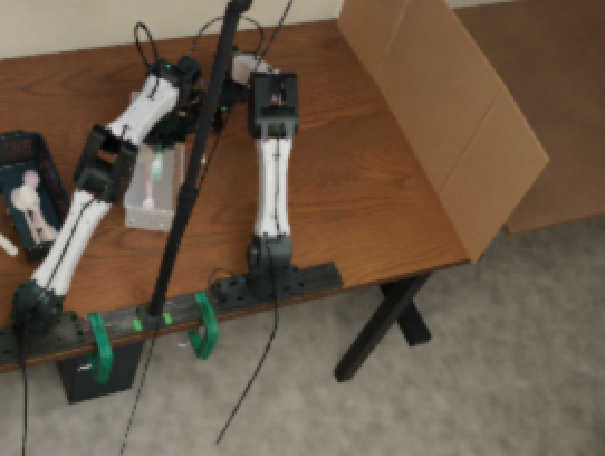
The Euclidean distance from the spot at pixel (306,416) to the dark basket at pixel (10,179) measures 1.18 m.
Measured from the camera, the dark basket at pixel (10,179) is 1.95 m away.
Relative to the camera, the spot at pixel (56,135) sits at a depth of 2.07 m.
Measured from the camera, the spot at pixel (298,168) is 2.21 m away.
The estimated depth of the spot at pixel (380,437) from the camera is 2.70 m.
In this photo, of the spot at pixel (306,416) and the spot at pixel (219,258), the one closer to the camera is the spot at pixel (219,258).
